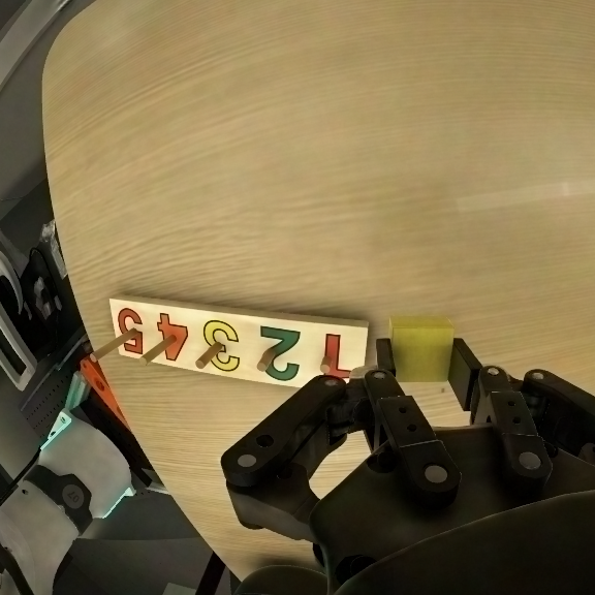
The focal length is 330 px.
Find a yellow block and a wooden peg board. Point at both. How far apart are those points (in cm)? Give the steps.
Yellow block: at (416, 334), depth: about 15.5 cm
Wooden peg board: at (317, 340), depth: about 22.5 cm
Gap across the image: about 5.4 cm
Depth gap = 22.5 - 15.5 = 7.0 cm
Total distance = sqrt(gap across the image^2 + depth gap^2) = sqrt(5.4^2 + 7.0^2) = 8.8 cm
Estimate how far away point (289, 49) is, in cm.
17.7
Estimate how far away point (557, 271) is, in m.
0.206
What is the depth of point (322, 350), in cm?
22.7
